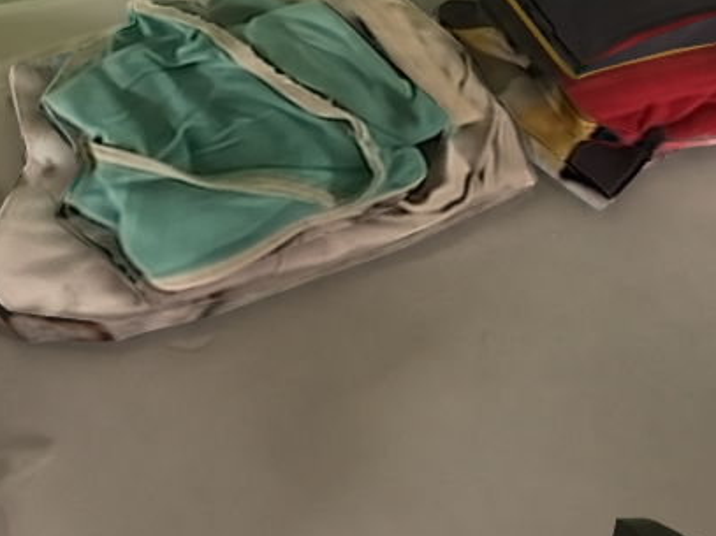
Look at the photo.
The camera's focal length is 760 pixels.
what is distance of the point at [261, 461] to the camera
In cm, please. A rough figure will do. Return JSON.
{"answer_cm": 28}
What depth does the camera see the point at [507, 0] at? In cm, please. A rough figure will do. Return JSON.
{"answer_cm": 42}
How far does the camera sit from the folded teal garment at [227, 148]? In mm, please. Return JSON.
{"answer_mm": 324}
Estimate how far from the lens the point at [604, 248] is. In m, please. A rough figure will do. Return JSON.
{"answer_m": 0.36}
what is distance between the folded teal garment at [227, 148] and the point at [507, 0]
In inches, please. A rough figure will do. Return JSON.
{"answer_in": 8}
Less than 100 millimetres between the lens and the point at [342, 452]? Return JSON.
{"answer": false}
